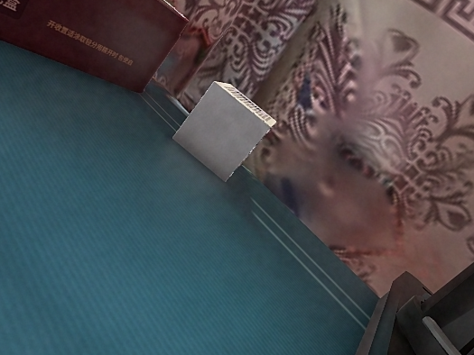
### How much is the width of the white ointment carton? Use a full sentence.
Edge to edge, the white ointment carton spans 44 mm.

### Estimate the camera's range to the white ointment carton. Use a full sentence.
The distance from the camera to the white ointment carton is 224 mm.

